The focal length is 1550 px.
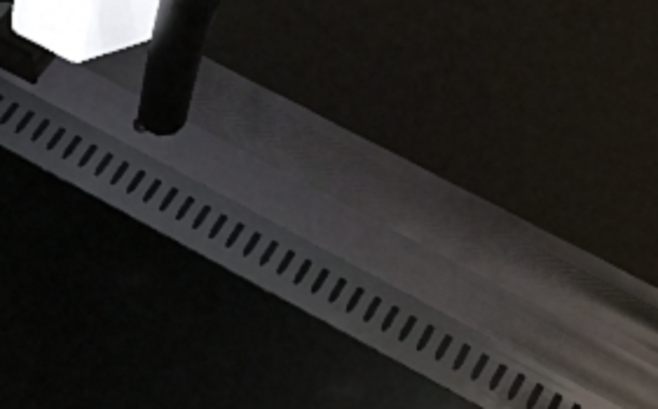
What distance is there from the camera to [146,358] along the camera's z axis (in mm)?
830

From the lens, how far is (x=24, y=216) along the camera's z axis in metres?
0.863

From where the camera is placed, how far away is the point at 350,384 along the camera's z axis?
832 mm

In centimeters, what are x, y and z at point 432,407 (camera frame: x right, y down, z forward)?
(5.4, 10.7, 82.9)

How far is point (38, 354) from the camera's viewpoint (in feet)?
2.715

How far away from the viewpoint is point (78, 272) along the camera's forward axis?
85.0 centimetres

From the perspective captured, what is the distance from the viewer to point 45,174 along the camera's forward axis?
876 millimetres

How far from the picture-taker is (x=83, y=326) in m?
0.836

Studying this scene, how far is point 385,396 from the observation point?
0.830 metres

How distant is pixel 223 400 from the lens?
82.3cm
